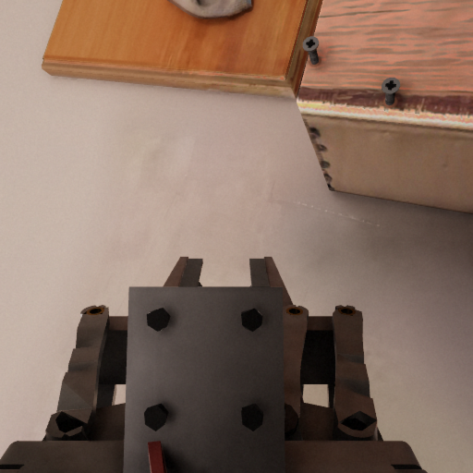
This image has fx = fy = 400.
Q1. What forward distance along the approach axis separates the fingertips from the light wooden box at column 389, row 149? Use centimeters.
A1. 2.8 cm

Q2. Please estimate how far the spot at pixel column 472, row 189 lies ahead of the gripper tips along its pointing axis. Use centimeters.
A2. 4.7 cm

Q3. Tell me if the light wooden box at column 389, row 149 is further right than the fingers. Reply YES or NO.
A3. YES

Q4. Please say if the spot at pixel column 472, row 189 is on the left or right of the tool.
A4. right

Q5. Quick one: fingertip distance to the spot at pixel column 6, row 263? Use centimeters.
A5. 32.1 cm

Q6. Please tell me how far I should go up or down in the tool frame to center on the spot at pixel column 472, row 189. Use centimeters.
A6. up: 3.7 cm

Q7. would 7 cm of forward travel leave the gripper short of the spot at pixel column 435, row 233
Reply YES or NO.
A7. YES

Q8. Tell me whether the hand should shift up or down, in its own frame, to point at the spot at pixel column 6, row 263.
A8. down

